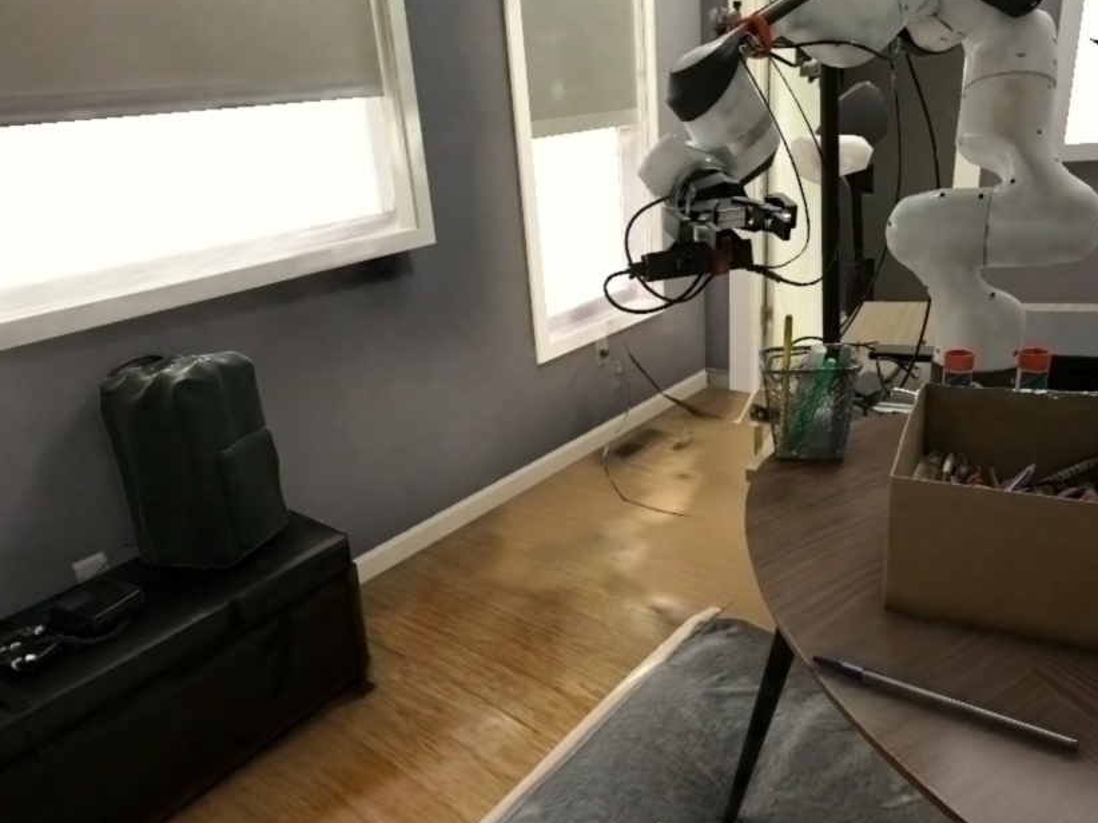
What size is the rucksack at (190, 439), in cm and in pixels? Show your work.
Actual size: about 53.5 cm
Opposite edges: (168, 355), (225, 567)
Size in pixels = sqrt((225 - 168)^2 + (567 - 355)^2) = 220 px
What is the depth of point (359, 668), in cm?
206.4
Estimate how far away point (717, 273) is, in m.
1.02
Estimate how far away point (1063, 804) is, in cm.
41.9
